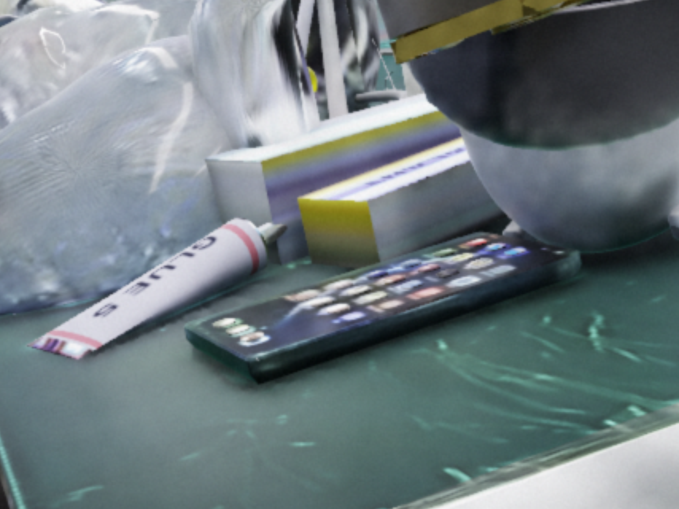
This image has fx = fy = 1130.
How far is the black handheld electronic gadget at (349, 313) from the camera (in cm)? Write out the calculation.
Actual size: about 16.9 cm
Endpoints: (211, 357), (564, 247)
Size in the image = sqrt((564 - 211)^2 + (357 - 247)^2) = 370 px
Depth = focal length * actual size / size in the image = 1130 * 16.9 / 370 = 51.6 cm
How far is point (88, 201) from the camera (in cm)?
66.1
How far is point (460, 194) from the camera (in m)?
0.612
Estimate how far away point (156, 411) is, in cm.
44.5
